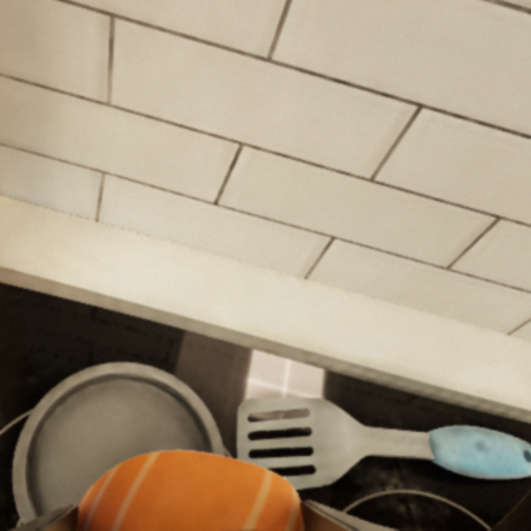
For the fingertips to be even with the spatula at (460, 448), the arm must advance 6 centimetres.
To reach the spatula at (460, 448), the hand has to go right.
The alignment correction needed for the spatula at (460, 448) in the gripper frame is 10 centimetres right and 4 centimetres down.
